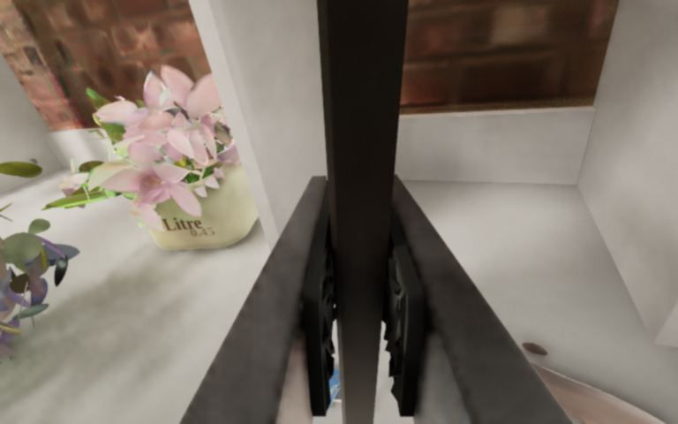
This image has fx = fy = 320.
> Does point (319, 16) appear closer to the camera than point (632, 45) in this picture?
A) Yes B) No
A
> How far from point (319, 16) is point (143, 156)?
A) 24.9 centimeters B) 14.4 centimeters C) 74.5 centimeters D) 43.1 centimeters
A
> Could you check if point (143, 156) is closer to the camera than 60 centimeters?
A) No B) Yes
B
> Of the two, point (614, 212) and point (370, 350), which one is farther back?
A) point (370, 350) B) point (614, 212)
B
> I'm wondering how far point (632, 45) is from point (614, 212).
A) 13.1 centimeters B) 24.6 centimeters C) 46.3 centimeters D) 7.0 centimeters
A
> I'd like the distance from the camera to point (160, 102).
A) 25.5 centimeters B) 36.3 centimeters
A
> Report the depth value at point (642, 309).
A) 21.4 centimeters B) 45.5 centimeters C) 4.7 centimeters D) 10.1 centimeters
A
